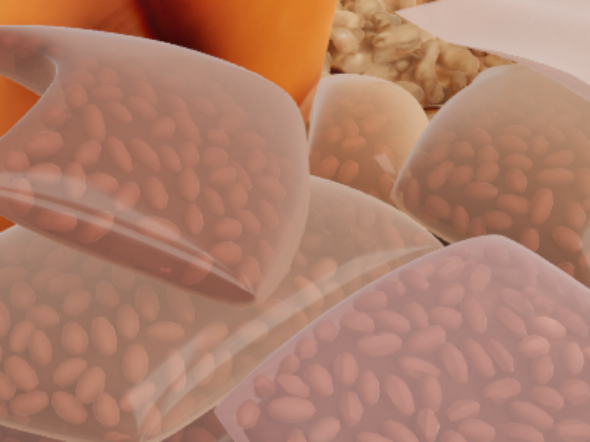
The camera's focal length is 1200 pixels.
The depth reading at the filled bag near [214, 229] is 39.0 centimeters.
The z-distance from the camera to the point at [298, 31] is 54.2 centimeters.
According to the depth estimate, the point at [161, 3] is 47.6 centimeters from the camera.
